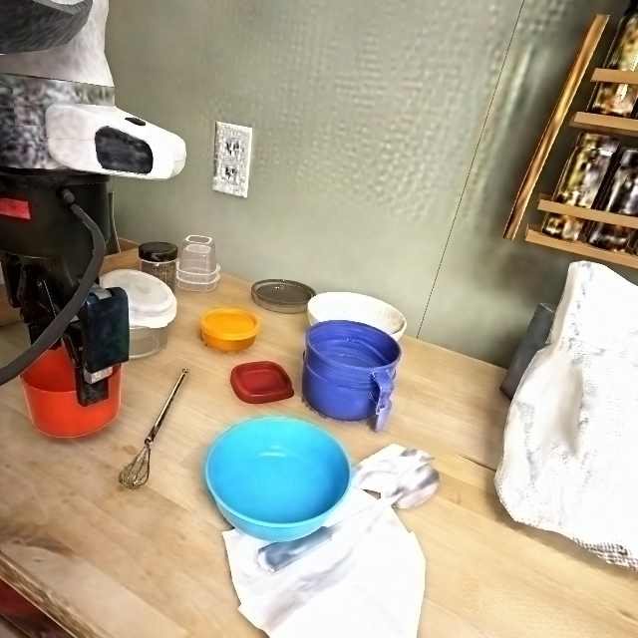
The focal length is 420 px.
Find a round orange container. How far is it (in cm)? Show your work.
Location: (229, 330)
Edge pixels: (200, 323), (260, 323)
Apparent span = 260 - 200 = 60 px
Physical span ≈ 7.7 cm
Distance from the camera = focal length × physical span / apparent span = 420 × 7.7 / 60 = 53.9 cm
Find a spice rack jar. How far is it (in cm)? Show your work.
Location: (583, 160)
Edge pixels: (567, 162), (603, 176)
Apparent span = √((603 - 567)² + (176 - 162)²) = 39 px
Physical span ≈ 3.9 cm
Distance from the camera = focal length × physical span / apparent span = 420 × 3.9 / 39 = 42.0 cm
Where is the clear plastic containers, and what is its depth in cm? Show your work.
Location: (206, 268)
Edge pixels: (196, 281), (201, 236)
Apparent span = √((201 - 196)² + (281 - 236)²) = 45 px
Physical span ≈ 7.7 cm
Distance from the camera = focal length × physical span / apparent span = 420 × 7.7 / 45 = 71.9 cm
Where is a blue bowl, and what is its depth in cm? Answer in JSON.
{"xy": [283, 472], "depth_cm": 37.9}
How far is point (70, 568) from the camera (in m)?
0.282
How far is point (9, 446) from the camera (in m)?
0.364
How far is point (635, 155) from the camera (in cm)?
42.7
